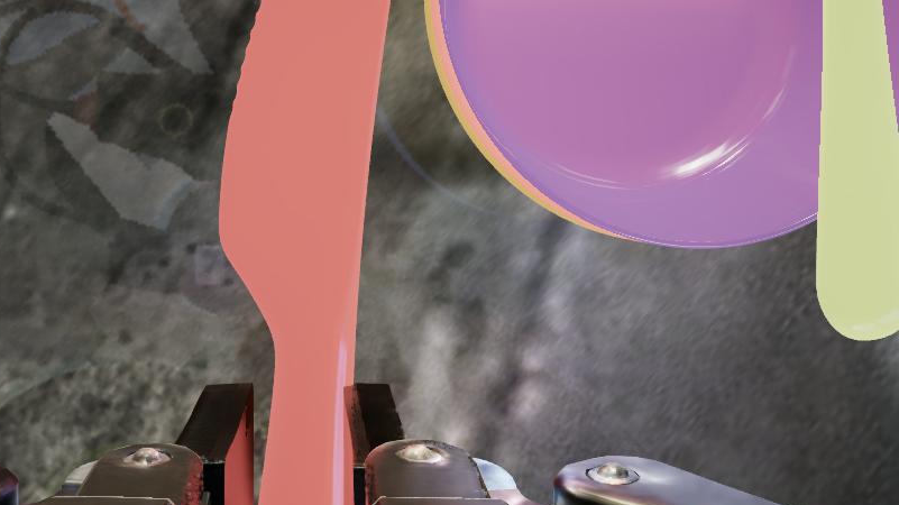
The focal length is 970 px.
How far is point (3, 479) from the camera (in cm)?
9.6
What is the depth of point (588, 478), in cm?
9.5
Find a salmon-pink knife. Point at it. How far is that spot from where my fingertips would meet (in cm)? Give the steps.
Where the fingertips would meet: pixel (296, 455), depth: about 14.6 cm
Salmon-pink knife: pixel (309, 265), depth: about 14.2 cm
Ahead = object depth - fingertip depth = 14.2 - 14.6 = -0.4 cm
Right of the fingertips: about 0.2 cm
Down from the fingertips: about -2.9 cm
Straight-line distance = sqrt(ahead^2 + right^2 + down^2) = sqrt((-0.4)^2 + 0.2^2 + (-2.9)^2) = 2.9 cm
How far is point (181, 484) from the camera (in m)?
0.094
